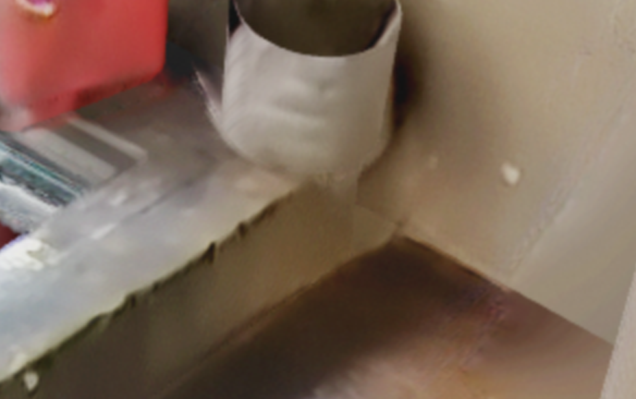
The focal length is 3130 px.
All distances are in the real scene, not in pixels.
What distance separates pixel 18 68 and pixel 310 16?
0.971ft

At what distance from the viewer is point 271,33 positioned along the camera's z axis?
297.9cm

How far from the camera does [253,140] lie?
288.7cm

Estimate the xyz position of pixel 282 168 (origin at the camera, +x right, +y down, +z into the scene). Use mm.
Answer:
(-33, -28, 2887)

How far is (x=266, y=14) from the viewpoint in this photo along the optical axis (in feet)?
9.71

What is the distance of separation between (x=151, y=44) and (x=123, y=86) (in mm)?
48

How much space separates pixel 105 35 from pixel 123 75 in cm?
5.6

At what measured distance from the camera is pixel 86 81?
2911 millimetres

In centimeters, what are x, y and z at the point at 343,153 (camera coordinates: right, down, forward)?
(2.3, -4.2, 288.0)

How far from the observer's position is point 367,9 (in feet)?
9.62

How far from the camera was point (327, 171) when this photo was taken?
2888mm

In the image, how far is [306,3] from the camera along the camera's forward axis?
296.4 centimetres

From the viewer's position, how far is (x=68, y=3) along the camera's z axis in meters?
2.84

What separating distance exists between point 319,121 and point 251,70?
76 mm
